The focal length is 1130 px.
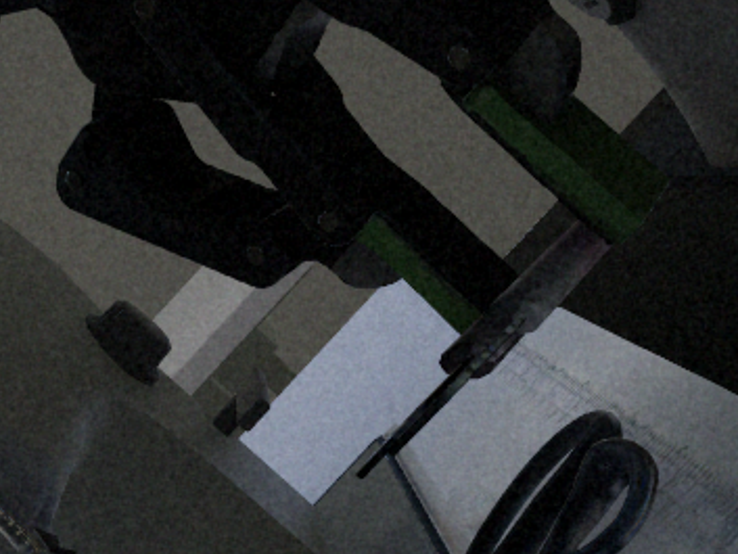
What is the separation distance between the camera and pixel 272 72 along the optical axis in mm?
229

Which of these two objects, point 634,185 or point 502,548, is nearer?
point 634,185

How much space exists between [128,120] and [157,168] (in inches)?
0.51

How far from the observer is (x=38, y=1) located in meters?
0.22

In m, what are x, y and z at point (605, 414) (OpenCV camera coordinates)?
(0.088, 0.052, 0.431)

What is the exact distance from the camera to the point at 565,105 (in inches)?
8.71

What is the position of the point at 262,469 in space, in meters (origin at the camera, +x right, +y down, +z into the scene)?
(-0.059, 0.107, 0.627)

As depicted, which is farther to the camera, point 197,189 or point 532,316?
point 197,189

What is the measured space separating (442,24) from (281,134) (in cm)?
4.1

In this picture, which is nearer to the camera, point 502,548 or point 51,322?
point 502,548

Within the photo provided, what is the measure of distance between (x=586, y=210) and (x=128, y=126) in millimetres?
104

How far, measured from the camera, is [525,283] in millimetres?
192

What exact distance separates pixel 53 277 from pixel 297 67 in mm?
380

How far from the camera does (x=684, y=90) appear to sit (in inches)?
21.02

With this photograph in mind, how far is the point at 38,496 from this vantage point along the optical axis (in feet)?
1.13

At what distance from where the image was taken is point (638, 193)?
214mm

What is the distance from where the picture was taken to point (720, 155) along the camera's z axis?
1.788ft
